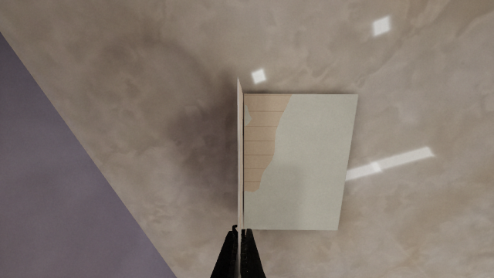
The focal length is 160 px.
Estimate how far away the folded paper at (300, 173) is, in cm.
15.2
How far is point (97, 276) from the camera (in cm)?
18.1
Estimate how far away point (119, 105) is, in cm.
14.2
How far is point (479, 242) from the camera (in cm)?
17.7
